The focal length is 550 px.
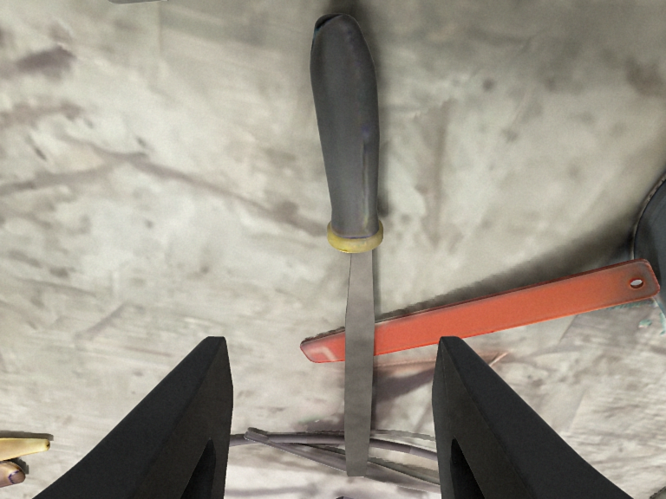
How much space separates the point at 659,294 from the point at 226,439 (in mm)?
119

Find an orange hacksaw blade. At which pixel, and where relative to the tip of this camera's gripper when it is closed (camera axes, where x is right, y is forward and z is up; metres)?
(519, 305), offset (0.053, 0.068, 0.002)

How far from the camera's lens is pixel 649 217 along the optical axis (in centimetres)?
14.4

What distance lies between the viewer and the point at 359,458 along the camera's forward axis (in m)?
0.210

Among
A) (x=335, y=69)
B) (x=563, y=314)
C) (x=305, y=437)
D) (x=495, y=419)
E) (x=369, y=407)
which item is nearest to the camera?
(x=495, y=419)

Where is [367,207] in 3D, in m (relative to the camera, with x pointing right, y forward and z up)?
(0.008, 0.133, 0.010)

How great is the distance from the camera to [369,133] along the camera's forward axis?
0.395 ft

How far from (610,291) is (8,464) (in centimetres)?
22.9

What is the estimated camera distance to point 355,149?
4.79 inches

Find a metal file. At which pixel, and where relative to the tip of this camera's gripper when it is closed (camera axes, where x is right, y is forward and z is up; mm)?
(342, 50), offset (2, 20, 57)

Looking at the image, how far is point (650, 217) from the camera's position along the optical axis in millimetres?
143

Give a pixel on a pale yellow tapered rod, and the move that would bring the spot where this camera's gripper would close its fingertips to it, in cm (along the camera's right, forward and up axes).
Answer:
(36,444), offset (-11.2, 12.1, -5.6)

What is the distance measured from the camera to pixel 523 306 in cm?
15.7

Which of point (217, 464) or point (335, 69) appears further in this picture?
point (335, 69)

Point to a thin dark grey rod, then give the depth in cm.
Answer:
(328, 457), 21.7 cm

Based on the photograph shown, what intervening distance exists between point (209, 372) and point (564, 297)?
0.366ft

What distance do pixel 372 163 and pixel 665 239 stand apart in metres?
0.077

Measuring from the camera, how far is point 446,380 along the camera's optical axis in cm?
8.0

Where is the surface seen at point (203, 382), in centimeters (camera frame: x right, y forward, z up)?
(-1.6, 7.0, -1.7)

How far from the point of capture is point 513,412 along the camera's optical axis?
62mm
